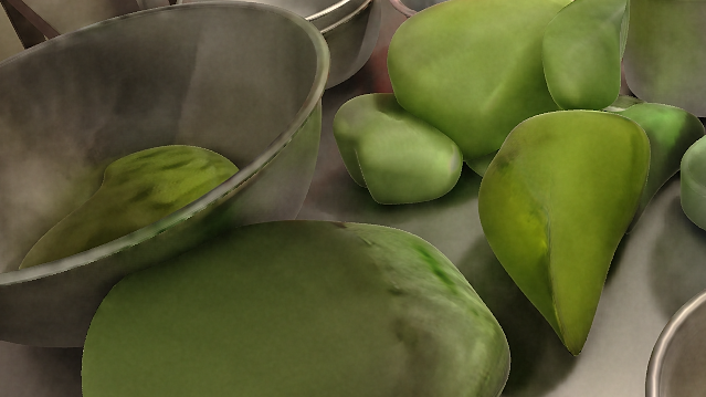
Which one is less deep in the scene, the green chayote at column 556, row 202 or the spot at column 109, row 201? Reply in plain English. Going with the green chayote at column 556, row 202.
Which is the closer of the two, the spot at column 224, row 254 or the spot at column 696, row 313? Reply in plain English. The spot at column 696, row 313 is closer.
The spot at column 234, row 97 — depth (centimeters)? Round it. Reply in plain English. About 63 cm from the camera.
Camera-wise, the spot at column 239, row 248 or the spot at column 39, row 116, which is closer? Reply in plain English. The spot at column 239, row 248, I think.
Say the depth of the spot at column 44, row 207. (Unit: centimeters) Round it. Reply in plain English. 62 cm or so.
